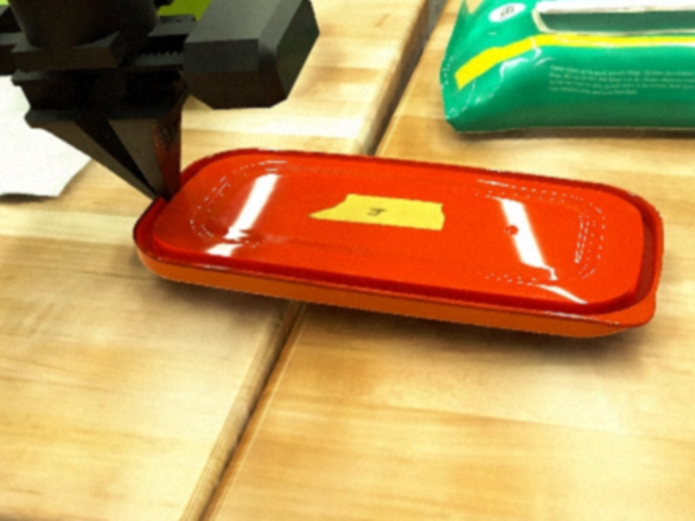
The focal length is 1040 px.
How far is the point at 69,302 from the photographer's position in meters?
0.483

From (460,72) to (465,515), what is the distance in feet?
1.085

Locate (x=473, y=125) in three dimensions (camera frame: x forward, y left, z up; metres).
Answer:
(0.596, -0.072, 0.077)

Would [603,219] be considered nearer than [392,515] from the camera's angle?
No

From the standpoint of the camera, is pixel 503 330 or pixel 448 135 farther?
pixel 448 135

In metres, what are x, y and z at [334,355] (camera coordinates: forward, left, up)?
(0.441, 0.006, -0.040)

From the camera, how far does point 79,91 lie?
0.469 metres

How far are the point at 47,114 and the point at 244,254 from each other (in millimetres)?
109

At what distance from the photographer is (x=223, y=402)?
16.50 inches

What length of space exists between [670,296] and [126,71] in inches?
10.24

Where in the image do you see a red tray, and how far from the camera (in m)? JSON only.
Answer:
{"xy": [224, 199], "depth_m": 0.506}

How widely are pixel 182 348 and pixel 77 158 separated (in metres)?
0.195

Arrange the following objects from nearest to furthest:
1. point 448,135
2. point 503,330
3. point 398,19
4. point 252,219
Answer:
1. point 503,330
2. point 252,219
3. point 448,135
4. point 398,19

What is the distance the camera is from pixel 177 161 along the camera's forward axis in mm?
509

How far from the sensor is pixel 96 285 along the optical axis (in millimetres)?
494

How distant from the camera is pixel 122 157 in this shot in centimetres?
48.9

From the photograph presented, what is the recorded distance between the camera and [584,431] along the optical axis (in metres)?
0.396

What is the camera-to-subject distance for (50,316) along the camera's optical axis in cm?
47.4
